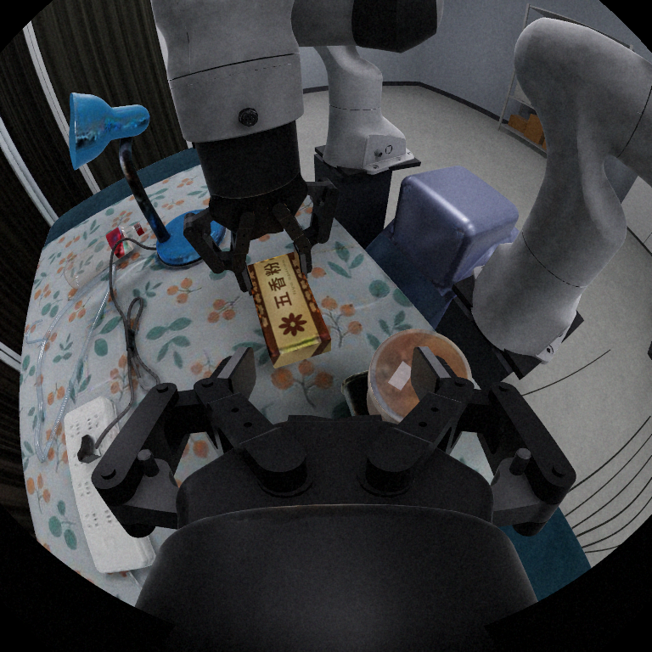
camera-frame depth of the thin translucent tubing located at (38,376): 13.0 inches
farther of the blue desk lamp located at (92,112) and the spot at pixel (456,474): the blue desk lamp located at (92,112)
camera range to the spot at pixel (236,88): 4.6 inches
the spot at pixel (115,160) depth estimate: 43.1 inches
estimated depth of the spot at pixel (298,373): 13.8 inches
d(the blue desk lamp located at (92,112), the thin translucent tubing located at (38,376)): 16.9 inches
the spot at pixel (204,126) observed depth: 5.3 inches
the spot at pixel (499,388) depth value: 3.9 inches
